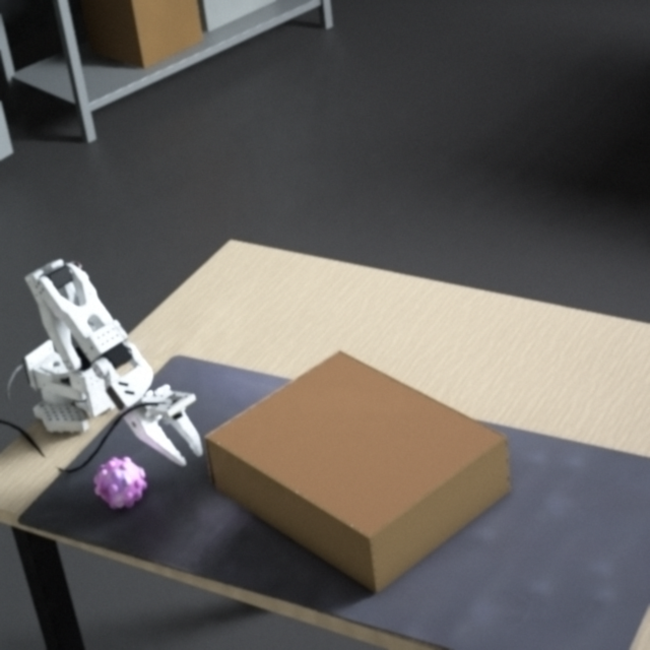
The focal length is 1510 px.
Of the two, the point at 270,379 and the brown cardboard box near 385,475, the one nearest the camera is the brown cardboard box near 385,475.
The range from the camera to the point at 506,579 is 1.8 m.
Measured point to point, the point at 146,640 and the brown cardboard box near 385,475 are 1.1 m apart.
The point at 146,640 lies at roughly 2.8 m from the camera.
Seen from the camera, the point at 340,631 lies at a depth of 1.8 m.
From where the picture was taken, the point at 253,294 is about 2.4 m away.
